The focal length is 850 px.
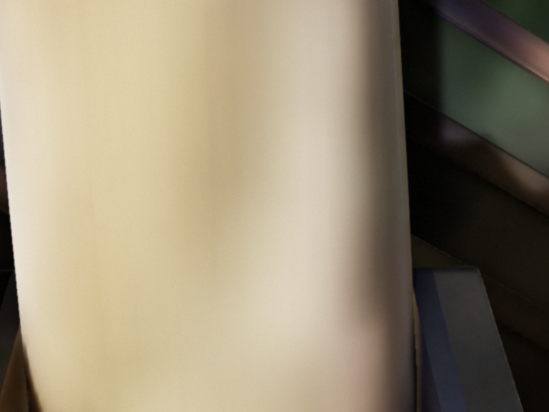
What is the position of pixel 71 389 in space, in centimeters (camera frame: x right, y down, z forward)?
(-1.8, 1.6, 7.5)

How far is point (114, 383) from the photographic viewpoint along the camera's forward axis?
0.236ft

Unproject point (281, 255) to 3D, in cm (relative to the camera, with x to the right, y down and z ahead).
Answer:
(0.1, 0.4, 7.0)

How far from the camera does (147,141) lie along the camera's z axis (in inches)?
2.69

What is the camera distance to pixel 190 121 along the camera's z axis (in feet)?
0.223

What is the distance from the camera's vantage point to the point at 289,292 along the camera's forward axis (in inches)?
2.79

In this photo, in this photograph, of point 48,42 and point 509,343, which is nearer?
point 48,42

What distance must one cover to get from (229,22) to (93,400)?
0.112ft

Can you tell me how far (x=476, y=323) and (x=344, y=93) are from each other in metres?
0.028

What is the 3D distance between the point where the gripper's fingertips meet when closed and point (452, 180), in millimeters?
51

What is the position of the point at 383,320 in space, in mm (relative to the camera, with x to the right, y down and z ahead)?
(10, 10, 78)

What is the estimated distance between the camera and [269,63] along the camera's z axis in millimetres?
69

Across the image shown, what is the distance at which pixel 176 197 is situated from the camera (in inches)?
2.70

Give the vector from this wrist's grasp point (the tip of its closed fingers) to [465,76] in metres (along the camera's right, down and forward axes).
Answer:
(0.036, -0.034, 0.035)

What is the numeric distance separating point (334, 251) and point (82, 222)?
2.2cm

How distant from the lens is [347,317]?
0.243ft

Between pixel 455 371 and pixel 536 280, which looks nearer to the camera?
pixel 455 371

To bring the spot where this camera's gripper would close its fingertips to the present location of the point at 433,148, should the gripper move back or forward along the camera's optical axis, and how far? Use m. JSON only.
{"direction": "forward", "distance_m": 0.032}

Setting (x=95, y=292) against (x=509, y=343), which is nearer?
(x=95, y=292)

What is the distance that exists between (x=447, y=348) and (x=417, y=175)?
0.176ft

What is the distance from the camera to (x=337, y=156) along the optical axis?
0.237 ft

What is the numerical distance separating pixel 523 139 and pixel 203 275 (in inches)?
3.27

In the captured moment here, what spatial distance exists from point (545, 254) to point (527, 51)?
0.032 m

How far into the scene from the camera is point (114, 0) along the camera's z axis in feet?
0.221

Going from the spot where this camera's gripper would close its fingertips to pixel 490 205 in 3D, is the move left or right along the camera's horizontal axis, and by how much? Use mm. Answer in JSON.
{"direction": "right", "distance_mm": 40}
